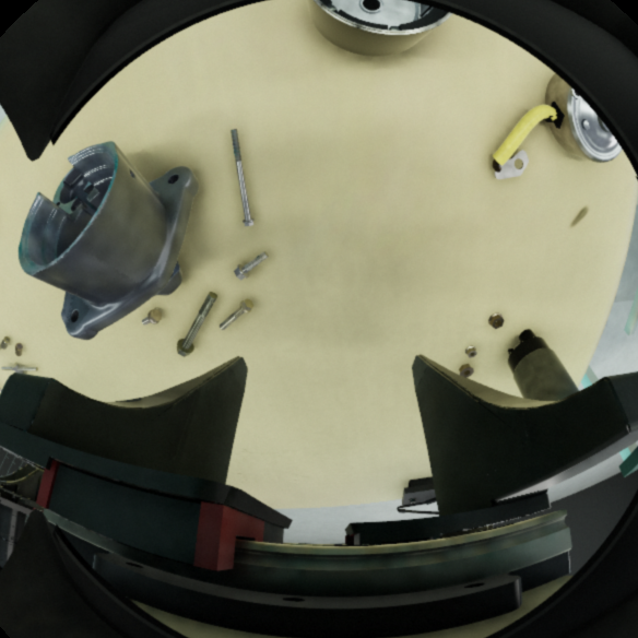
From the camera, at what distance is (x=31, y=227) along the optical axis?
10.4 cm

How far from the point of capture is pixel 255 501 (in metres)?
0.036

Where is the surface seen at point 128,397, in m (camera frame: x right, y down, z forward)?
(-0.246, 0.098, 0.327)

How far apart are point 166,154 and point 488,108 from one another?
0.699 ft

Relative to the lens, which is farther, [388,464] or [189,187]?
[388,464]

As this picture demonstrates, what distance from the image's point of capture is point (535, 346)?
0.731ft

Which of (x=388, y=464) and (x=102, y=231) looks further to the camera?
(x=388, y=464)

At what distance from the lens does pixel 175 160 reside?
168mm

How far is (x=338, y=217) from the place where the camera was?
0.194 meters

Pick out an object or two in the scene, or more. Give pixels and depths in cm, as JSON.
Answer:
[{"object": "grey drive housing", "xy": [102, 243], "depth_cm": 10.5}]

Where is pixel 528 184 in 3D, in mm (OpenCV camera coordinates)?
(149, -99, 166)

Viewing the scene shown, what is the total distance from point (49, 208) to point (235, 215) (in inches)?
4.88

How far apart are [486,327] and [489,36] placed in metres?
0.235

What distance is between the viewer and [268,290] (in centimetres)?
23.0

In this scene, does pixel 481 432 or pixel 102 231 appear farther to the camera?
pixel 102 231

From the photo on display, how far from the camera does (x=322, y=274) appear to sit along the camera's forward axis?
0.724 ft

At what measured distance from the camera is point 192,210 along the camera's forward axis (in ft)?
0.626

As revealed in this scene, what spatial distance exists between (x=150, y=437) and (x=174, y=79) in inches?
7.93
